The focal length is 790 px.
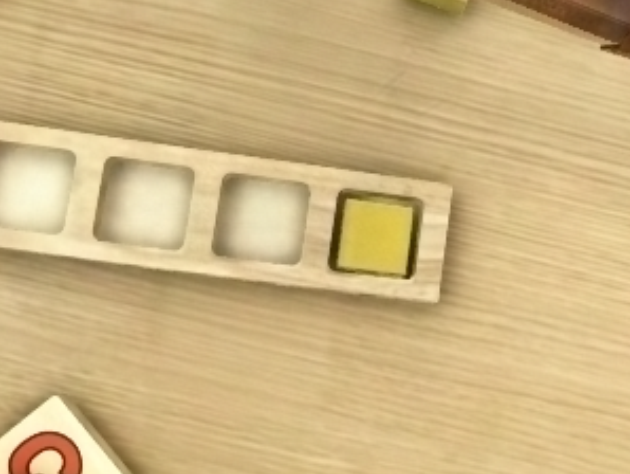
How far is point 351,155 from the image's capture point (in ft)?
1.201

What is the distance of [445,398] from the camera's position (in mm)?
354

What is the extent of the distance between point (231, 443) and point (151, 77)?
169mm

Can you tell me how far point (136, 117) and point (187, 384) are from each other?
0.122 meters

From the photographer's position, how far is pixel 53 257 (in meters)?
0.360

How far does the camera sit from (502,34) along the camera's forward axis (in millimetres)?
373

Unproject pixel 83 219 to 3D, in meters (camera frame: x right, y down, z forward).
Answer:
(-0.098, -0.008, 0.347)

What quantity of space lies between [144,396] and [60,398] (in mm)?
34

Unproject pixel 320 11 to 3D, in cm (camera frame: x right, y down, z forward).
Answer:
(0.3, -10.6, 37.3)

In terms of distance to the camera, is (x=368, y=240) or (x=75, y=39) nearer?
(x=368, y=240)

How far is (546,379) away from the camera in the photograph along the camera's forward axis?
35.6 cm

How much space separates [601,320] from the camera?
1.177 feet

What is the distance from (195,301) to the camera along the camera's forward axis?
0.358m

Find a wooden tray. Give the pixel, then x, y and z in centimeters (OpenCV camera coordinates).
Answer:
(214,221), at (-4.3, -0.7, 34.8)

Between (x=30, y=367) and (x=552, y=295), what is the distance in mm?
235

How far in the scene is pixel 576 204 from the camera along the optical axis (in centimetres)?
36.5

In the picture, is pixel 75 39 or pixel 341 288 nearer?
pixel 341 288
